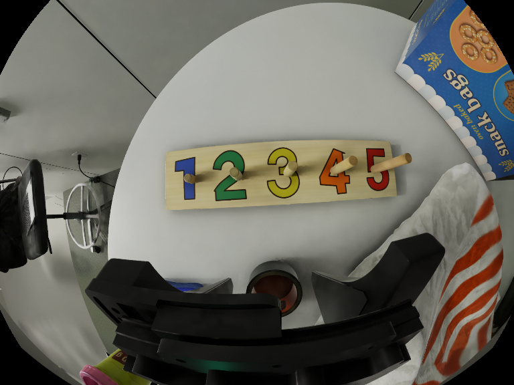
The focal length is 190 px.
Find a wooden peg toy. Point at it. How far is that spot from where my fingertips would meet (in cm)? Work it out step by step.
Where the fingertips would meet: pixel (272, 279), depth: about 15.2 cm
Wooden peg toy: pixel (209, 174), depth: about 16.3 cm
Ahead = object depth - fingertip depth = 16.3 - 15.2 = 1.1 cm
Right of the fingertips: about -5.3 cm
Down from the fingertips: about -8.9 cm
Total distance = sqrt(ahead^2 + right^2 + down^2) = sqrt(1.1^2 + (-5.3)^2 + (-8.9)^2) = 10.4 cm
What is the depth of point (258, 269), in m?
0.154
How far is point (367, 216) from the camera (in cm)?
16.7
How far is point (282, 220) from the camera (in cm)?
17.1
